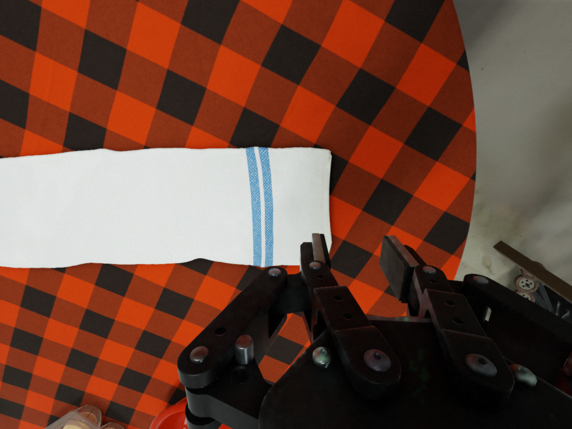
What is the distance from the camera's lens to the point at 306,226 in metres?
0.297

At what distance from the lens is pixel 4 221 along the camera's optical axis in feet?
1.025

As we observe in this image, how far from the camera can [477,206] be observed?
3.456 feet

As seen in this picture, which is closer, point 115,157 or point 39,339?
point 115,157

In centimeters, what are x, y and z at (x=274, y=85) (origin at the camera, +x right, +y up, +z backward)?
(-1.1, 12.5, -25.6)

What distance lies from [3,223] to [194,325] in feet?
0.843

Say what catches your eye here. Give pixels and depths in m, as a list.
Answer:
- white towel (81, 220): 0.307 m

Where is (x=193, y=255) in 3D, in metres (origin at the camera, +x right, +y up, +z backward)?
(-0.111, -0.049, -0.316)

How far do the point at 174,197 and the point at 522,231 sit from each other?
1.349 meters

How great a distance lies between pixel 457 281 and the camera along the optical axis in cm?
12.1

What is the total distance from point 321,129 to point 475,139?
155 millimetres

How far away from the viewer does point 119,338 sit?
0.370m

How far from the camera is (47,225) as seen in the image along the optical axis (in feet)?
1.022

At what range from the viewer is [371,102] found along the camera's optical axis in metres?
0.258

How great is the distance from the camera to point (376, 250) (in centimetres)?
30.9

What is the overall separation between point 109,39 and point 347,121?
0.240m

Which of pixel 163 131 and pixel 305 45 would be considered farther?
pixel 163 131

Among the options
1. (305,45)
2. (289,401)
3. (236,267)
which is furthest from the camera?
(236,267)
